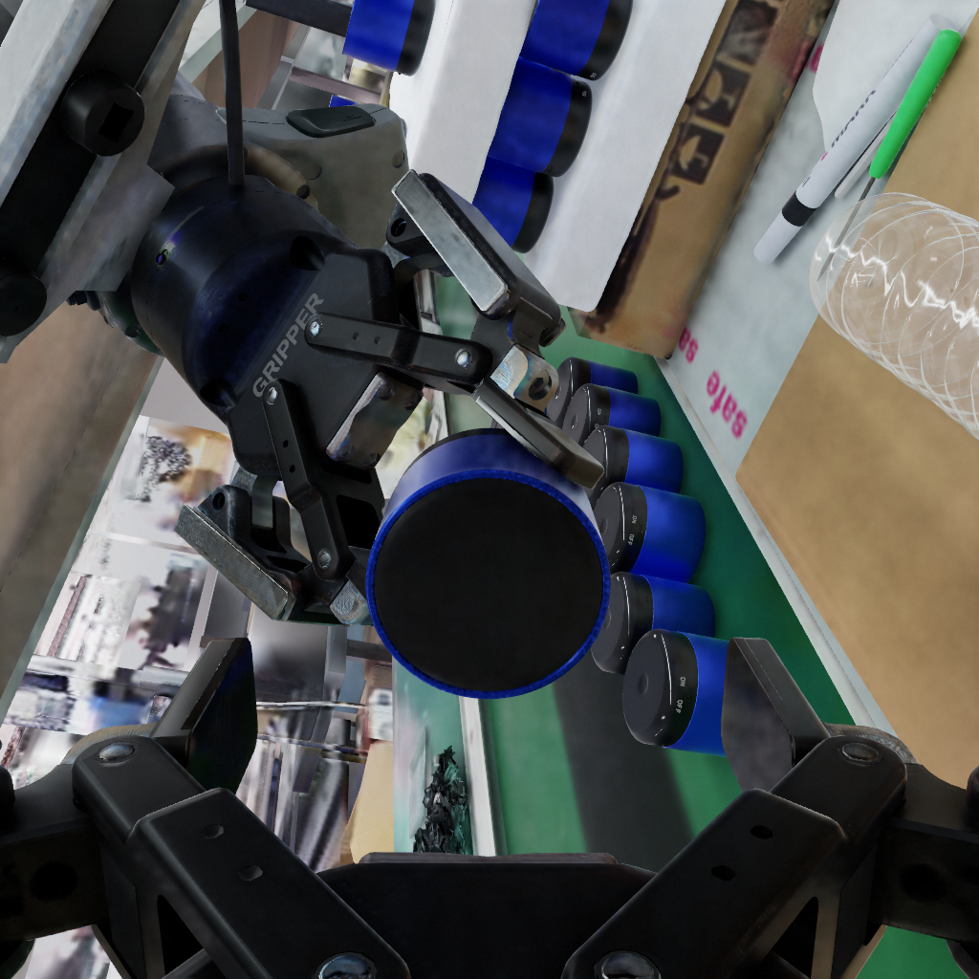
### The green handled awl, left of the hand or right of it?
Right.

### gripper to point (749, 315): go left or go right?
Right.

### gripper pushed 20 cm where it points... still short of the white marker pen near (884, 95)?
Yes.

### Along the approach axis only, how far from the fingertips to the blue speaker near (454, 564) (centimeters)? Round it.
5 cm.

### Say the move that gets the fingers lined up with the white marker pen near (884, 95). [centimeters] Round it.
18 cm to the right; 14 cm up.

